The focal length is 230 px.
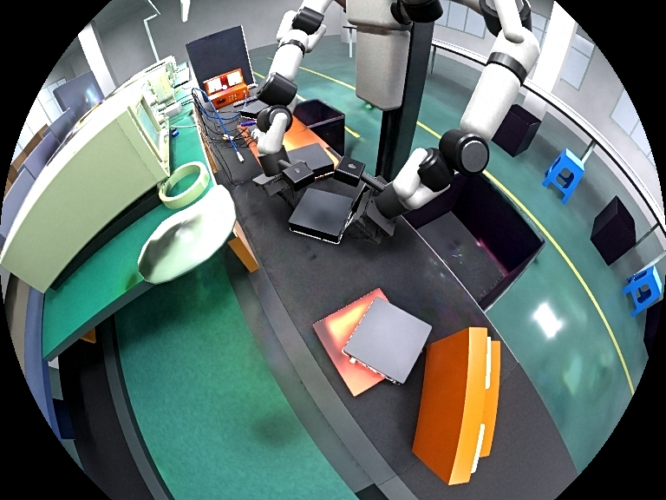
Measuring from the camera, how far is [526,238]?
651 millimetres

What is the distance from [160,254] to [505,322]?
1.577m

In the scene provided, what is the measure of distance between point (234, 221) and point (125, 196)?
20.4cm

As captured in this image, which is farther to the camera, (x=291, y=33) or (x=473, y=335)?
(x=291, y=33)

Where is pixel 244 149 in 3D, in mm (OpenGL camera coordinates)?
(-284, 320, -650)

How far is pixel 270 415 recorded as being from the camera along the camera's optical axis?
12.23 inches

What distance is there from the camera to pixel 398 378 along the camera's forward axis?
0.291m

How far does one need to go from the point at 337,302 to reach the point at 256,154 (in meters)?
0.502

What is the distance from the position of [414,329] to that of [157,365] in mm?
512

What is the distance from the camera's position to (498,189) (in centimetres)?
69.7

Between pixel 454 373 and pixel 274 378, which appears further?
pixel 274 378

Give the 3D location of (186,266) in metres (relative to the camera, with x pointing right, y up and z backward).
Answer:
(-0.180, -0.020, -0.244)

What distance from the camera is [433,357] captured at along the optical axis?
0.307 metres

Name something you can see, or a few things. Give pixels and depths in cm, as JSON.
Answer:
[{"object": "bench oscilloscope", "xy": [118, 148], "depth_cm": 19.5}]

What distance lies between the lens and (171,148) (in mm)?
412

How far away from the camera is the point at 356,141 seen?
1953 millimetres

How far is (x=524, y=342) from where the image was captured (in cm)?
99.1

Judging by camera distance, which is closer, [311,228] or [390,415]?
[390,415]
